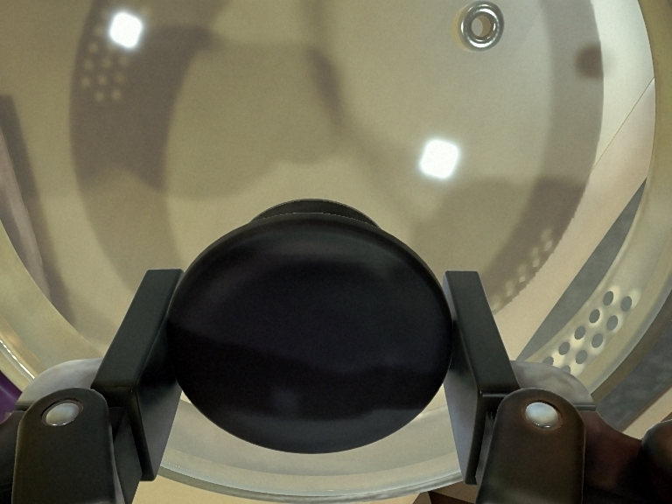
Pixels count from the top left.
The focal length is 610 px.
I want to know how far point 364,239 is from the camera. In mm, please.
103 millimetres.
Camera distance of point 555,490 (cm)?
7.5 centimetres.
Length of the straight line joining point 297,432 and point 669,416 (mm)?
1418 millimetres.
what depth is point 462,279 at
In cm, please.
12.1 centimetres.
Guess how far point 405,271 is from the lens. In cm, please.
10.6 centimetres.
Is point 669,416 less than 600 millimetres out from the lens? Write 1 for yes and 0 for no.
0
